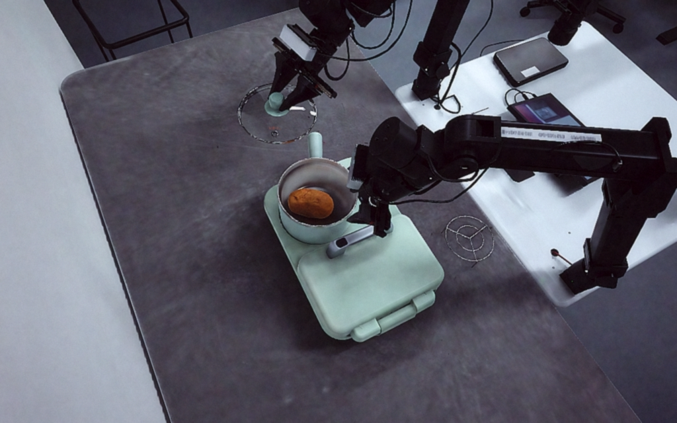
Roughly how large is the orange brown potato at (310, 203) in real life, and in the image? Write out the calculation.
Physical span ≈ 9.4 cm
Edge pixels: (288, 200), (333, 206)
Span in the image = √((333 − 288)² + (206 − 200)²) = 45 px
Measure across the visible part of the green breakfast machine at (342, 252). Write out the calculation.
Physical span ≈ 25.6 cm
Edge pixels: (296, 274), (410, 220)
Span in the image = √((410 − 296)² + (274 − 220)²) = 126 px
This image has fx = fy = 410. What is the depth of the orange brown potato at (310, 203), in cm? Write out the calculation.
Distance = focal length × physical span / span in the image = 410 × 9.4 / 45 = 85.6 cm
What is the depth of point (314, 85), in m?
0.746
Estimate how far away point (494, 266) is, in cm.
90.3
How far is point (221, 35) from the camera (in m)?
1.176
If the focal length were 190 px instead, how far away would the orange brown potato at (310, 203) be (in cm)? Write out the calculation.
Distance = focal length × physical span / span in the image = 190 × 9.4 / 45 = 39.7 cm
